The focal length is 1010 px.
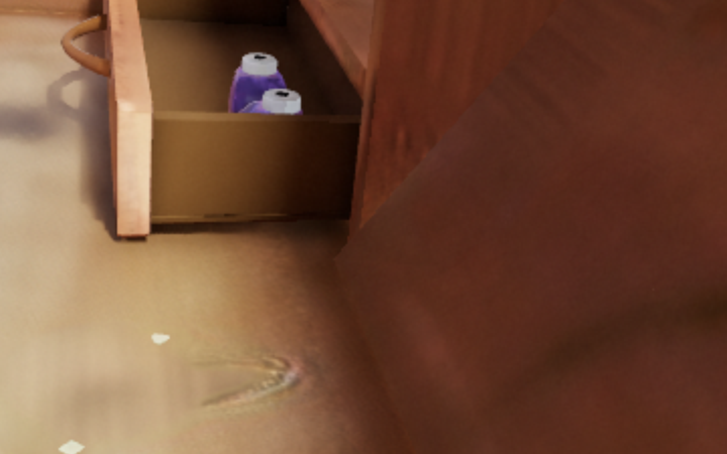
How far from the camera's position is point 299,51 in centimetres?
58.8

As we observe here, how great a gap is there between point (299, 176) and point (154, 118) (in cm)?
5.8

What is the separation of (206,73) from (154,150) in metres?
0.165

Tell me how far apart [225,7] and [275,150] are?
25.0 centimetres

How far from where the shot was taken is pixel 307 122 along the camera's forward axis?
1.278 ft

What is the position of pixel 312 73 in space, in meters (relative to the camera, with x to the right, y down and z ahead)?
(-0.028, -0.084, 0.556)

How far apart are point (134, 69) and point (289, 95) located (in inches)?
2.52

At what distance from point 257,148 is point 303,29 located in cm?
20.5

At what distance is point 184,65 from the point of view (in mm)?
545

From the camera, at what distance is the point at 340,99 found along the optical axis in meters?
0.495

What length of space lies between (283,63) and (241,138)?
18.8 centimetres

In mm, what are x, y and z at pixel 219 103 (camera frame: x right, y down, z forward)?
(-69, -60, 502)

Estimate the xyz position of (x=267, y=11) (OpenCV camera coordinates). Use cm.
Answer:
(-5.8, -13.2, 62.1)

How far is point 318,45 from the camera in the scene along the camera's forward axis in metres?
0.542

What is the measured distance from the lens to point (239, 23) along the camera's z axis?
621 millimetres

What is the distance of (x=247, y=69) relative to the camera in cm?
46.6

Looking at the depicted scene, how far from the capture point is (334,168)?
0.401 meters

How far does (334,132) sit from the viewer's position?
39.4cm
